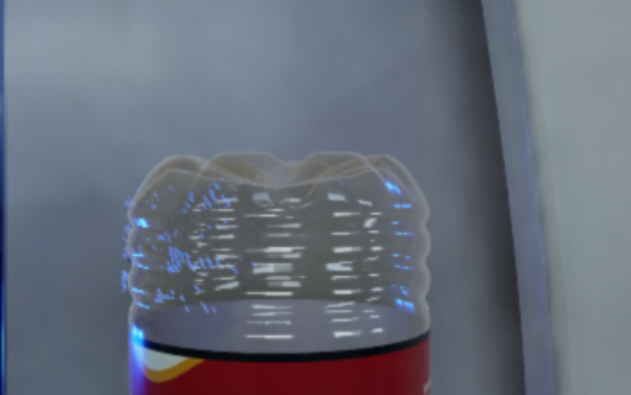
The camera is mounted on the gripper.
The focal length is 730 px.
Q: Please report the distance between the lens and the plastic bottle at (x=291, y=339). No need to be exact.
A: 13 centimeters
Q: Please report the distance between the lens and pixel (x=45, y=383). No need to be exact.
A: 19 centimeters
Q: Please report the distance between the lens and pixel (x=53, y=307). No need to be exact.
A: 19 centimeters
Q: Please report the distance between the lens and pixel (x=51, y=24). No need to be exact.
A: 19 centimeters
Q: Please report the distance between the lens and pixel (x=581, y=392). No need to be exact.
A: 16 centimeters
